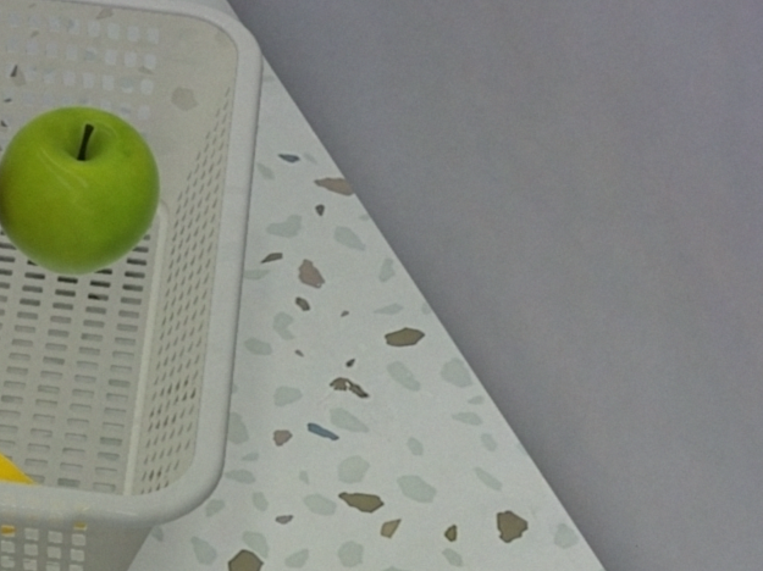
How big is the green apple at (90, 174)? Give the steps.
True size: about 8.1 cm
Opposite edges: (17, 248), (136, 129)
Size in pixels = sqrt((136 - 17)^2 + (248 - 129)^2) = 168 px
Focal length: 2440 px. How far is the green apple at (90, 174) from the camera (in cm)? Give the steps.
Depth = focal length * true size / size in pixels = 2440 * 8.1 / 168 = 117.6 cm
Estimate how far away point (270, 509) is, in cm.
111.4
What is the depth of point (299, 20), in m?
1.329
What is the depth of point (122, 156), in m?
1.155
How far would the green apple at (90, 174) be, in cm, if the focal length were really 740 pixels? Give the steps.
Depth = focal length * true size / size in pixels = 740 * 8.1 / 168 = 35.7 cm
